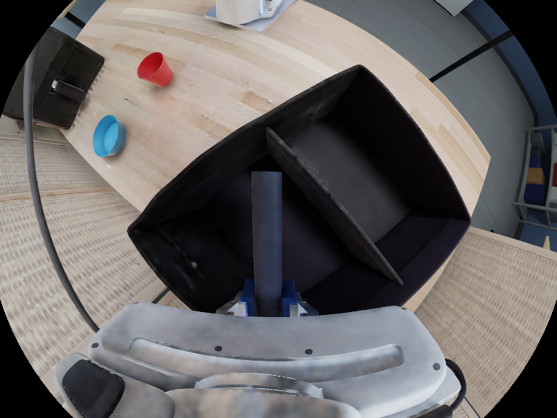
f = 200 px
[request] What's the distance to the surface at column 389, row 310 from the camera position? Answer in centimetres. Leave out the unit.
[reply] 10.8
[request] Seen from the camera, which is farther off, the blue book at column 262, row 183 or the red cup at column 156, row 70?
[reply] red cup
[request] Tell me the distance from the viewpoint to the surface at column 313, row 124. Answer in centimetres. Leave out the unit.
[reply] 40.1
[request] How much more distant from the viewpoint is the blue bowl at column 105, row 146 than the surface at column 231, row 144? Answer in centimetres. Leave out the unit.
[reply] 18.8
[request] Where along the depth axis is the surface at column 335, row 317, counting from the camera? Answer in centimetres. Leave out the unit.
[reply] 10.9
